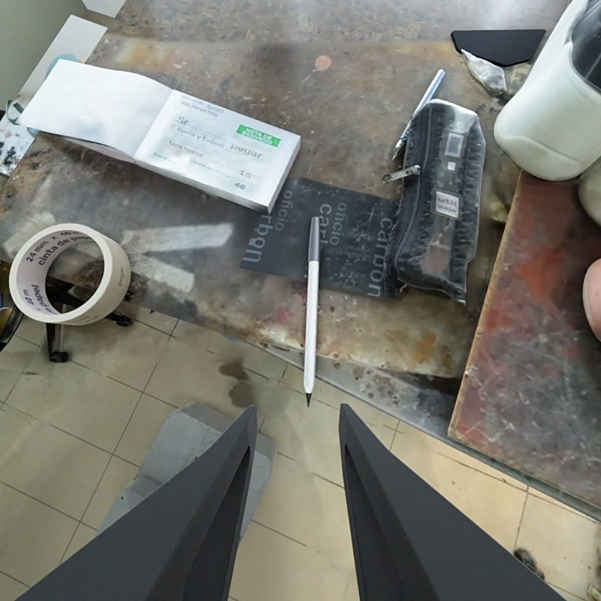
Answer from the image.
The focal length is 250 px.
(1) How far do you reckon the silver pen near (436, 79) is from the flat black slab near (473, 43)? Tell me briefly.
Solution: About 82 millimetres, straight-line.
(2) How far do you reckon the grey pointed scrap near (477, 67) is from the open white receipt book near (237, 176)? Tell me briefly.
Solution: About 310 millimetres, straight-line.
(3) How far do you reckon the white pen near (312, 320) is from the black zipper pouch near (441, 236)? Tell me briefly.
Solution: About 140 millimetres, straight-line.
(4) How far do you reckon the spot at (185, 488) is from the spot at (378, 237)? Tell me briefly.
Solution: About 256 millimetres, straight-line.
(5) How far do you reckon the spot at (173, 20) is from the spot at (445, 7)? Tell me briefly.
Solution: About 346 millimetres, straight-line.
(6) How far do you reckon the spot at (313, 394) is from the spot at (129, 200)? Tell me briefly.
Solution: About 1221 millimetres, straight-line.
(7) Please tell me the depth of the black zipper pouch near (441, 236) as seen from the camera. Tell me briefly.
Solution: 227 millimetres or so.
